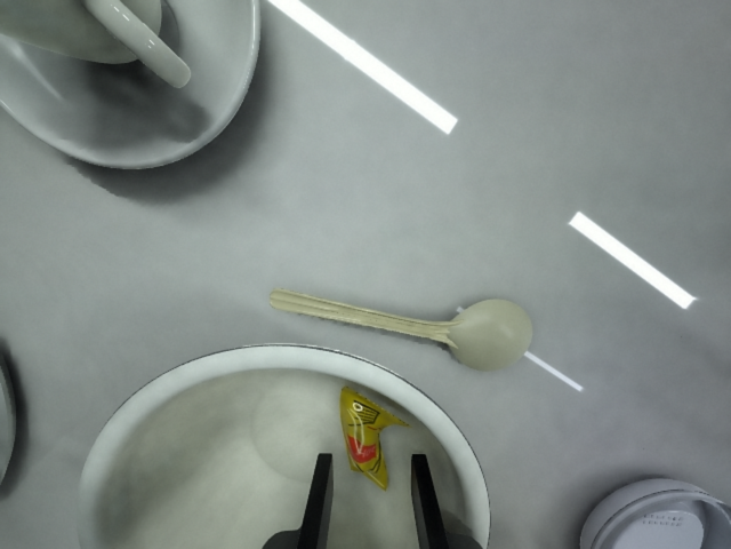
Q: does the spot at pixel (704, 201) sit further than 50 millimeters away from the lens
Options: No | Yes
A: Yes
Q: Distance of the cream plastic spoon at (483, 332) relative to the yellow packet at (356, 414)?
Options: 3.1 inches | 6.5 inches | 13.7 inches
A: 3.1 inches
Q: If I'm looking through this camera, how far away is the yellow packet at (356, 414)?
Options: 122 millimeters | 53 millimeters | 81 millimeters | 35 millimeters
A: 122 millimeters
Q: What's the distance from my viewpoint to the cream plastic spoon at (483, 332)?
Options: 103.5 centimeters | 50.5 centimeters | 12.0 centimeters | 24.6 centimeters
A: 12.0 centimeters
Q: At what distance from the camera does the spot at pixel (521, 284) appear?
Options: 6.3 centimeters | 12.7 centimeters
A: 12.7 centimeters
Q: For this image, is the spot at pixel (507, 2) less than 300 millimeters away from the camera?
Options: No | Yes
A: Yes
